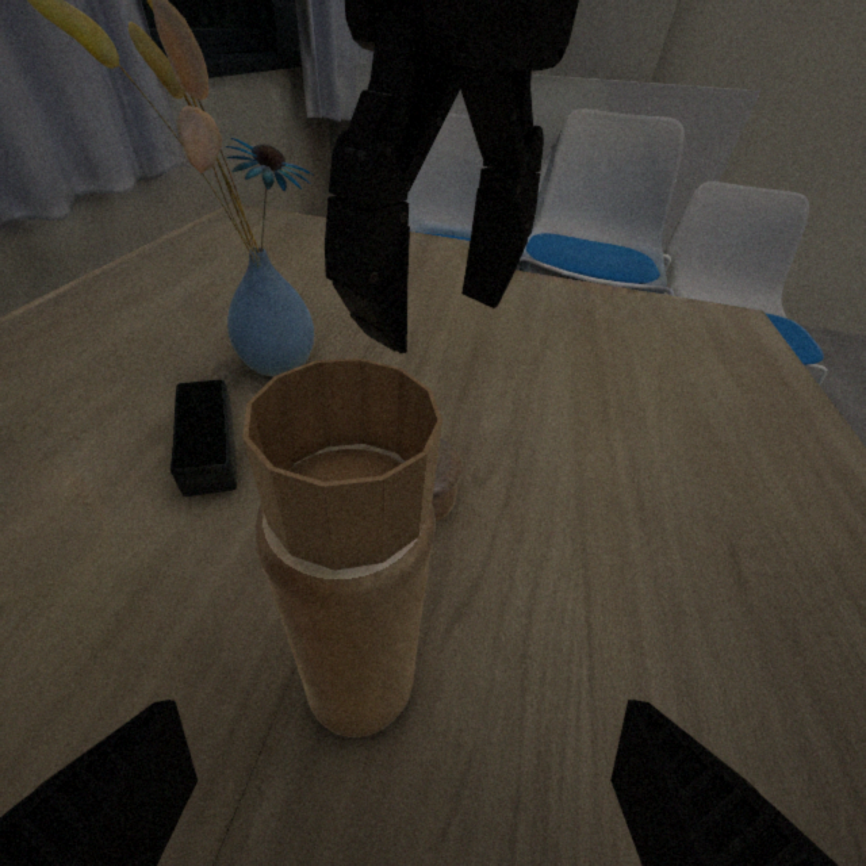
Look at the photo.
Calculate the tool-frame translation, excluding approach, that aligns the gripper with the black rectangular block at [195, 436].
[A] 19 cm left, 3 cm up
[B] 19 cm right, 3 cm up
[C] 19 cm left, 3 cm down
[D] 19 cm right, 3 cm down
[C] 19 cm left, 3 cm down
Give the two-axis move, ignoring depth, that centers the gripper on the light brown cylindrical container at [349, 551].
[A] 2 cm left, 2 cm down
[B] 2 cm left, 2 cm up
[B] 2 cm left, 2 cm up
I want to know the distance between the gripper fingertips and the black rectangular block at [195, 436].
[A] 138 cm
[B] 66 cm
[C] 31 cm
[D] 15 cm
[C] 31 cm
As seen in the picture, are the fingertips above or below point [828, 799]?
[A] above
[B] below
[A] above
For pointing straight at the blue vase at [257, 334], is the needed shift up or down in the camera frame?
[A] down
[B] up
[B] up
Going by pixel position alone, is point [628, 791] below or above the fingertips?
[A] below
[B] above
[A] below
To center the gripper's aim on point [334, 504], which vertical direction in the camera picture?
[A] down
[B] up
[B] up
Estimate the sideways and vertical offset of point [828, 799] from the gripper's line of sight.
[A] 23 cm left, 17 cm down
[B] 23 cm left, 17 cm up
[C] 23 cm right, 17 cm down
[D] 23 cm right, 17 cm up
[C] 23 cm right, 17 cm down
